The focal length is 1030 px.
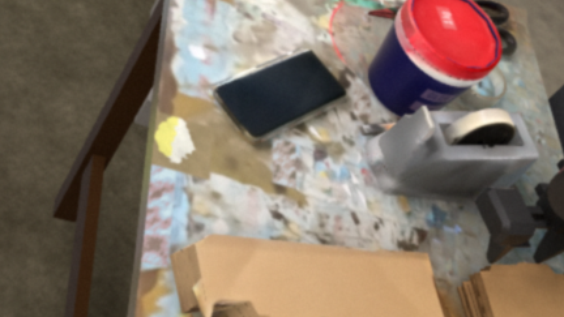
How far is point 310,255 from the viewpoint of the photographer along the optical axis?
1028 millimetres

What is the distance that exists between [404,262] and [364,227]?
0.233 ft

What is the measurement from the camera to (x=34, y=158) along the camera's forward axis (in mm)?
1846

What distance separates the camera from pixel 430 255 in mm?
1148

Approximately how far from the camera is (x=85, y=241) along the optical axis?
1553 millimetres

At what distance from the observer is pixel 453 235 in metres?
1.182

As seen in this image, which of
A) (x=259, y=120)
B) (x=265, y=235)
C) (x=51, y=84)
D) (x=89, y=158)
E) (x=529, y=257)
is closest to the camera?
(x=265, y=235)

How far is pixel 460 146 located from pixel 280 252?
27.5cm

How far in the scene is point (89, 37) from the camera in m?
2.062

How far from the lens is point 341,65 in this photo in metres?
1.260

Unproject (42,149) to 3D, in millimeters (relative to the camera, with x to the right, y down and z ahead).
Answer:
(-431, -16, 1864)

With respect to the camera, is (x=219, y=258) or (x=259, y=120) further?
(x=259, y=120)

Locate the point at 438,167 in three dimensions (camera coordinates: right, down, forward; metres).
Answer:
(0.176, 0.010, 1.153)

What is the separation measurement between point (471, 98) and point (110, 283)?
30.00 inches

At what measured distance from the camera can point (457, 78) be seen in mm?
1181

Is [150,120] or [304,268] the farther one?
[150,120]

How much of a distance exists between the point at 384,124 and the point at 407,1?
0.147 m
